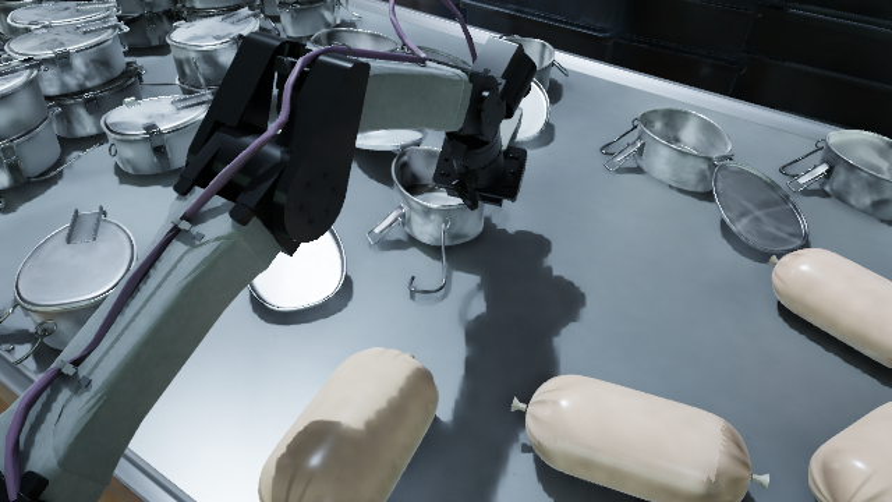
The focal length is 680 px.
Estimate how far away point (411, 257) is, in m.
0.844
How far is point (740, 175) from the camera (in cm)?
94.3
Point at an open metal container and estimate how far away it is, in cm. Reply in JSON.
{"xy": [867, 175], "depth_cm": 94.6}
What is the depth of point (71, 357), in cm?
39.2
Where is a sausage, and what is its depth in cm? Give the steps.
Location: (804, 275)
Edge pixels: (821, 328), (858, 265)
Span in the image = sqrt((858 - 821)^2 + (328 - 265)^2) = 73 px
True span: about 8.1 cm
Depth = focal length * true span / span in the image = 680 * 8.1 / 73 = 75.5 cm
